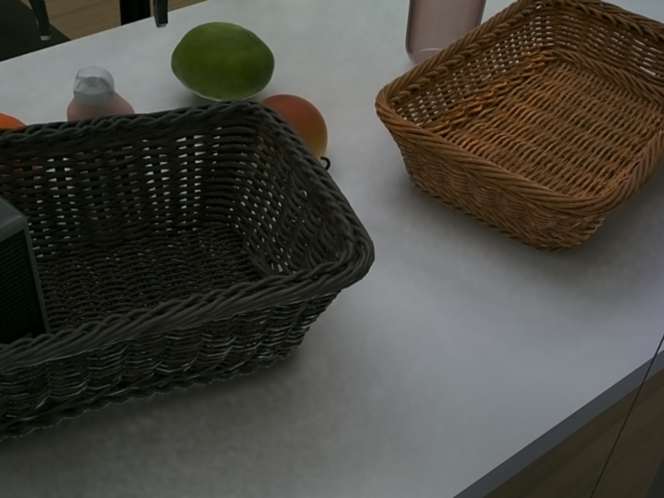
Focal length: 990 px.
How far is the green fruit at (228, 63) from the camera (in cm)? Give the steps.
Actual span: about 8.2 cm
Edges: (176, 46), (271, 78)
Span in pixels = sqrt((271 - 176)^2 + (78 - 46)^2) = 100 px
Distance = focal length * actual span / span in pixels = 990 * 8.2 / 100 = 81.2 cm
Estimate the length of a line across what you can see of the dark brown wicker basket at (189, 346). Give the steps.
Actual span: about 18.0 cm
Edges: (69, 121), (135, 398)
Span in pixels = sqrt((135 - 69)^2 + (398 - 121)^2) = 285 px
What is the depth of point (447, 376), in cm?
61.9
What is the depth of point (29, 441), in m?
0.565
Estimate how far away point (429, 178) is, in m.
0.741
